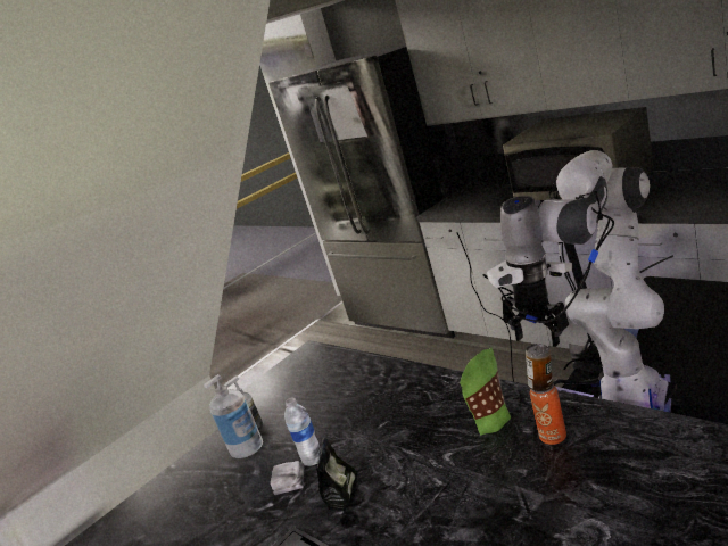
teleop here, will the white rectangular block located at (289, 480) fit between the pads at 0.2 feet open? True or false?
false

teleop here, will the orange can located at (544, 399) fit between the pads at 0.14 feet open? True or false?
false

When you look at this picture and think about how far things are from the camera, which would you say is nearer, the orange can located at (544, 399) or the large pump bottle located at (243, 427)?
orange can

Give the depth of the green snack bag located at (491, 407) relative to the camera. (Unit: feet) Number only.
5.5

